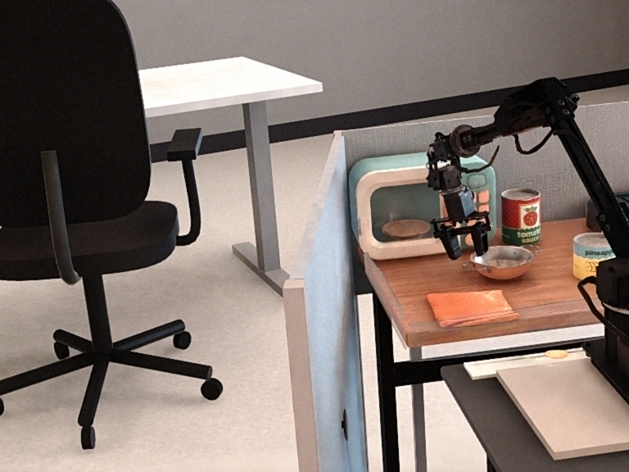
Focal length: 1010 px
Q: whether the pot seen at (488, 265) is farther from the viewer than the spot at pixel (37, 18)
(Y/N)
A: N
Q: What's the distance to the tomato sauce can seen at (522, 205) from the camera position (feet)?
A: 5.5 ft
Q: Depth check: is the spot at pixel (188, 297) in front of the spot at pixel (474, 258) from the camera's point of view? (Y/N)
A: N
Q: Is the separation between the spot at pixel (407, 375) and the camera under 11 ft? (Y/N)
A: Y
Q: Check: the spot at pixel (75, 26) nearer than 4 ft to camera? (Y/N)
A: N
Q: The spot at pixel (48, 467) — depth (feet)?
A: 8.0 ft
Q: What is the distance between the camera and the spot at pixel (367, 333) (feet)?
A: 10.0 ft
Q: Measure the straight-line distance from the pot seen at (488, 265) to the tomato sauce can seen at (522, 205). I need it in feet.
A: 0.5 ft
